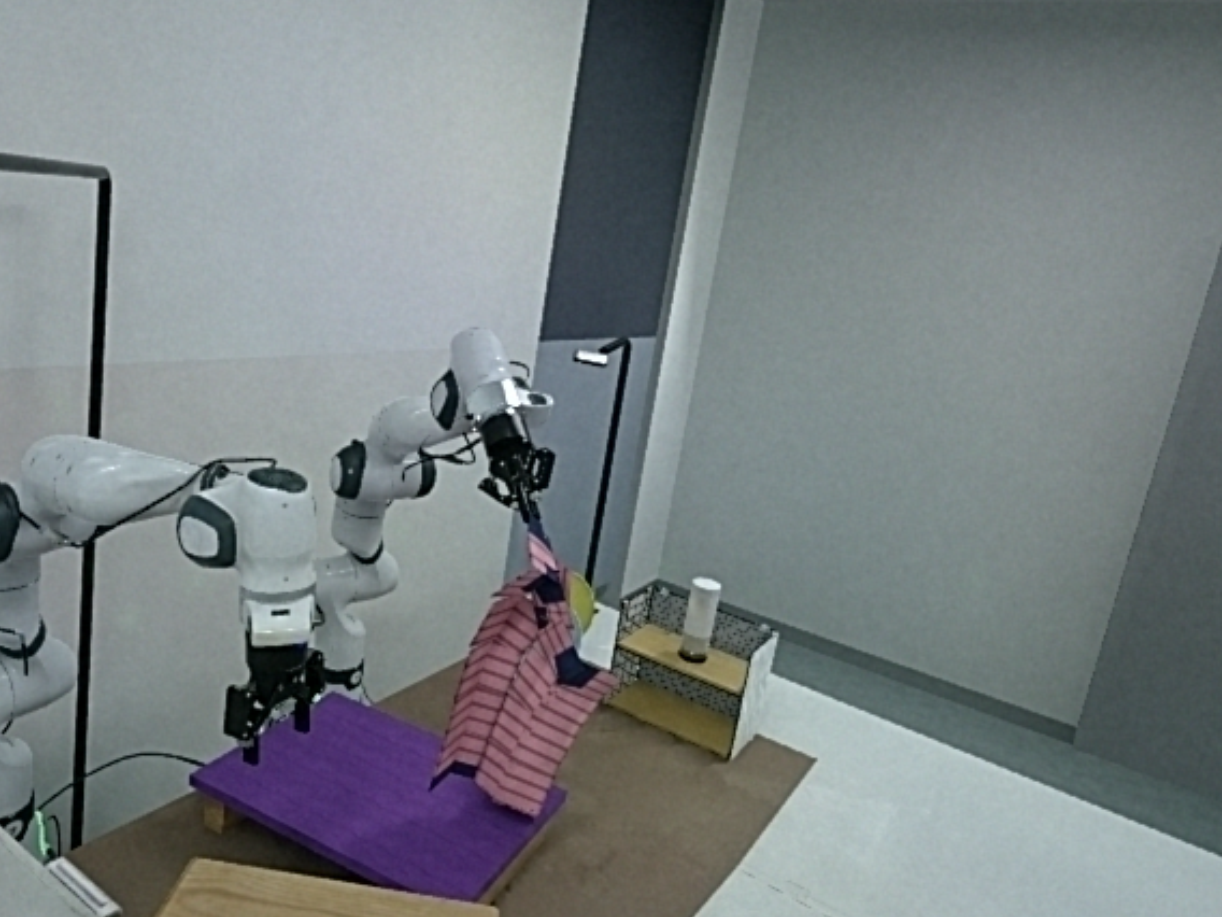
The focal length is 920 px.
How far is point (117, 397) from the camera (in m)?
1.995
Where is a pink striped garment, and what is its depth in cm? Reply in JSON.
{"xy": [521, 780], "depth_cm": 145.7}
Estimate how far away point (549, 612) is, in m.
1.386
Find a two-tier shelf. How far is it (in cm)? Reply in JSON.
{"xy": [726, 687], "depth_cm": 194.4}
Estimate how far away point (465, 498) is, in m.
3.212
